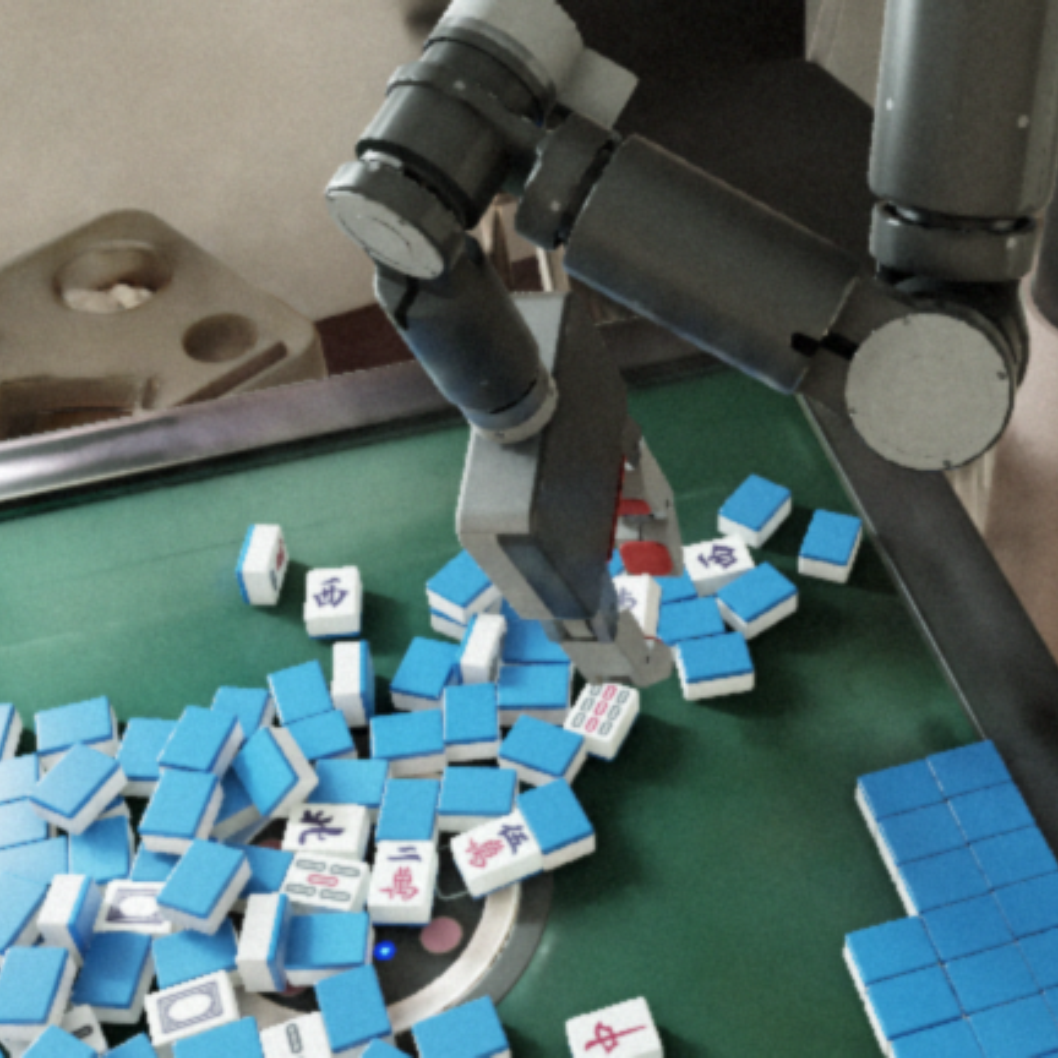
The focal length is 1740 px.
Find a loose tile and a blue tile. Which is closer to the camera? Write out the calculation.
Loose tile: pixel (172, 814), depth: about 103.0 cm
Blue tile: pixel (829, 554), depth: about 121.0 cm
Depths: 103.0 < 121.0
Closer: loose tile
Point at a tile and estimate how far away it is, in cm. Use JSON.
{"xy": [951, 777], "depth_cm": 107.6}
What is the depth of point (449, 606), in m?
1.159
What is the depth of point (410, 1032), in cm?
97.9
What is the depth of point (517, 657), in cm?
114.4
